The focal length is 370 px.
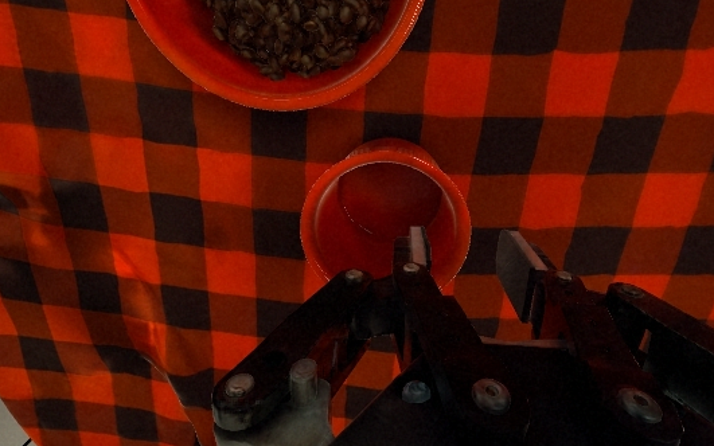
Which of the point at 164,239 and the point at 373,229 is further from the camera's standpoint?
the point at 164,239

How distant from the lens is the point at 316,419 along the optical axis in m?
0.080

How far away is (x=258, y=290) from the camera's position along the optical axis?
323 mm

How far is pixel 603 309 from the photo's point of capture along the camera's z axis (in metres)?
0.094

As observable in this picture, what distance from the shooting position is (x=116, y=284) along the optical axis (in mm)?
336

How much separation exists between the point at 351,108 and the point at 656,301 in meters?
0.204

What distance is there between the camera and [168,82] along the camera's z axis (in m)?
0.263

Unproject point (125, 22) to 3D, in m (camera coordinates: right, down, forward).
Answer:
(-0.153, -0.135, 0.251)

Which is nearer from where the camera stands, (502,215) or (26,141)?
(502,215)

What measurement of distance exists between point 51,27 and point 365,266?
0.875ft

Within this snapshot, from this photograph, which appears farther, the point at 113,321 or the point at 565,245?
the point at 113,321

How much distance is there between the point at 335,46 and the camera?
8.28 inches

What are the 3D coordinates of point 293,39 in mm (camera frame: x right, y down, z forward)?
(-36, -108, 215)

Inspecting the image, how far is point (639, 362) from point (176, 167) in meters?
0.295

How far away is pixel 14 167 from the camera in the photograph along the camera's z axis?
30.0cm

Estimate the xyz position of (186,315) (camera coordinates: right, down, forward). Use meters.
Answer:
(-0.144, 0.077, 0.338)

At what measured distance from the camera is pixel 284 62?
222 millimetres

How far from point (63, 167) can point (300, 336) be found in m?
0.301

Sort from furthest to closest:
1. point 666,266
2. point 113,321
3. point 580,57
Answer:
point 113,321 → point 666,266 → point 580,57

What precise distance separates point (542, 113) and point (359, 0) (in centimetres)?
14.0

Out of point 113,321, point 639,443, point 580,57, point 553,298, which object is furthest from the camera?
point 113,321

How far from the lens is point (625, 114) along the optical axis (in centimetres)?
23.5

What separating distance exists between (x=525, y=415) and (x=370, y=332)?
0.198 feet
